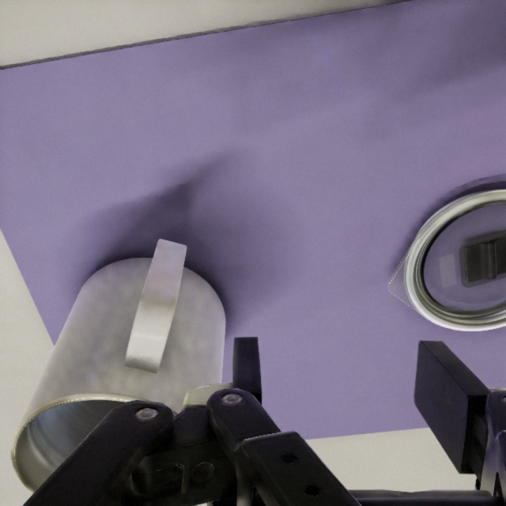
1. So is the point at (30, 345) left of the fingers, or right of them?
left
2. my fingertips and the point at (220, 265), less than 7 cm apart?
no
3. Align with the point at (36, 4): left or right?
left
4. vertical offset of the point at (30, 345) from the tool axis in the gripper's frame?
5.5 cm down
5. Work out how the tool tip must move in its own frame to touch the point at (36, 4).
11.3 cm left, 12.2 cm up and 8.8 cm forward
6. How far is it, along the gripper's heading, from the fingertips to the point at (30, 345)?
15.0 cm
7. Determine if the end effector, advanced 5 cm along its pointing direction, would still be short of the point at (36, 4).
yes
